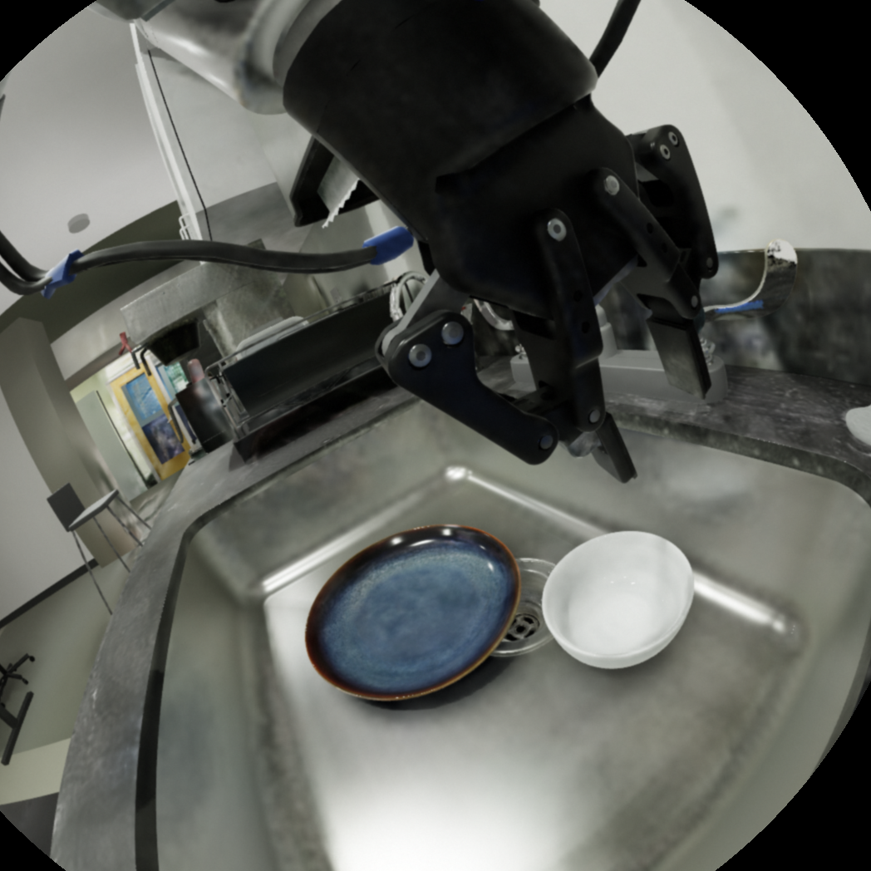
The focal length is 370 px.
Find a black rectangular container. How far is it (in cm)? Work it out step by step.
Position in the image: (278, 391)
Edges: (295, 321), (343, 413)
Size in the image = sqrt((343 - 295)**2 + (413 - 321)**2) = 104 px
Real size ~ 16.8 cm
Depth = focal length * real size / size in the image = 370 * 16.8 / 104 = 59.8 cm
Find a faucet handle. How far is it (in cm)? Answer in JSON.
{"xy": [770, 296], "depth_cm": 14.5}
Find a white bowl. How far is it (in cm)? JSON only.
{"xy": [597, 612], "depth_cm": 25.0}
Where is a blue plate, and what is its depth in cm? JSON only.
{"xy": [435, 595], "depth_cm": 35.4}
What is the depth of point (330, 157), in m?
0.393
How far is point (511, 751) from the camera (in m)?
0.184
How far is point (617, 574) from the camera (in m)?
0.265
